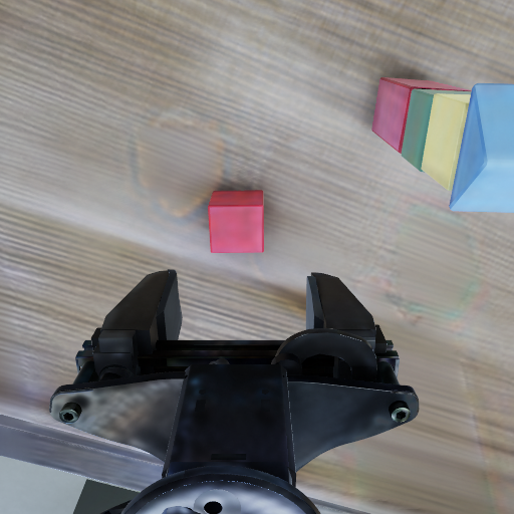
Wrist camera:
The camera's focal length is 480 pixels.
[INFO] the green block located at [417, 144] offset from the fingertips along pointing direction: 1.0 inches
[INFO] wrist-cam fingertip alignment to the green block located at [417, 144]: right by 2.8 inches, up by 2.2 inches
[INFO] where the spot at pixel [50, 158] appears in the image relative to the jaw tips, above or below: above
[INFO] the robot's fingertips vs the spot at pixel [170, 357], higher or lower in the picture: higher
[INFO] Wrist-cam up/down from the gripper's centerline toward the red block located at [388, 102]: up
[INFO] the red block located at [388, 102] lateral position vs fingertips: right by 2.8 inches
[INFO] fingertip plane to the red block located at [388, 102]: 3.2 inches
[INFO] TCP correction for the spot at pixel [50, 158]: left by 4.5 inches, up by 1.3 inches
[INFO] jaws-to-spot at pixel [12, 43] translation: left by 4.9 inches, up by 3.8 inches, forward by 4.3 inches
